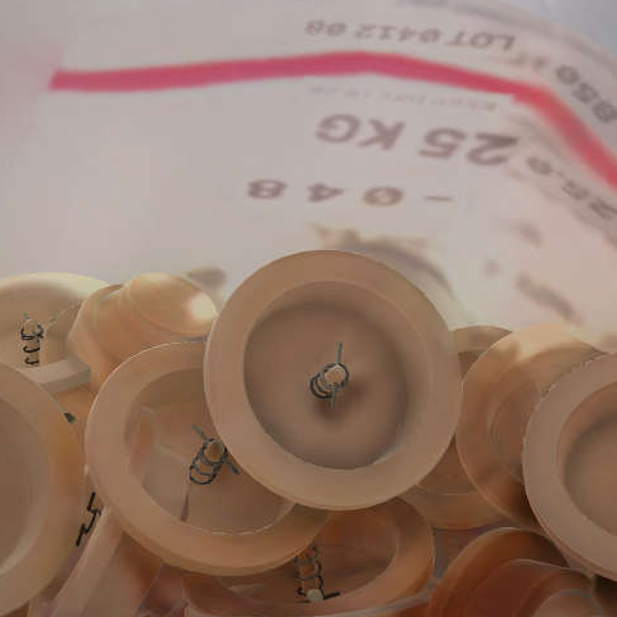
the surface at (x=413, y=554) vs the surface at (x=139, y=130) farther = The surface at (x=139, y=130)
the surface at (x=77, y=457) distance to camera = 37.6 cm
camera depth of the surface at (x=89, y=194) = 50.1 cm
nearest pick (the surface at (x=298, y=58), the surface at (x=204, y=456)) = The surface at (x=204, y=456)
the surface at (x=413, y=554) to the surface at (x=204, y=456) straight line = 7.0 cm
